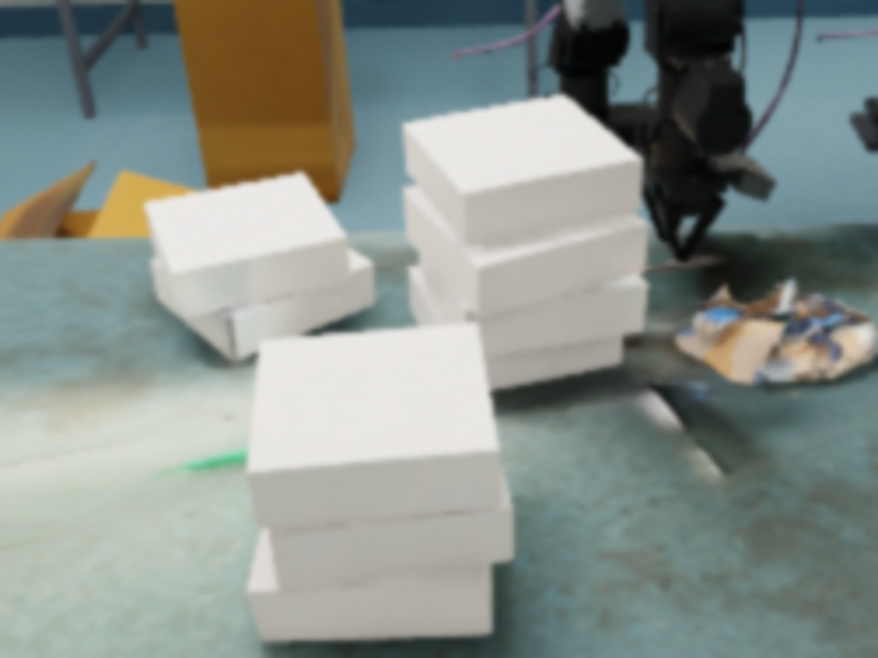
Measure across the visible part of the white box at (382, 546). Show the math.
True span ≈ 16.8 cm
Endpoints: (277, 575), (514, 511)
Apparent span = sqrt((514 - 277)^2 + (575 - 511)^2) = 245 px
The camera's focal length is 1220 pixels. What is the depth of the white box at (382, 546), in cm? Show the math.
Depth = focal length * true span / apparent span = 1220 * 16.8 / 245 = 83.7 cm
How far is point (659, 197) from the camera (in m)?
1.227
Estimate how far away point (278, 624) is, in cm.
86.9
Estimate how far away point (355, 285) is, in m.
1.239
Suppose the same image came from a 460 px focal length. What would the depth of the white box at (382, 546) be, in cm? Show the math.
Depth = focal length * true span / apparent span = 460 * 16.8 / 245 = 31.5 cm
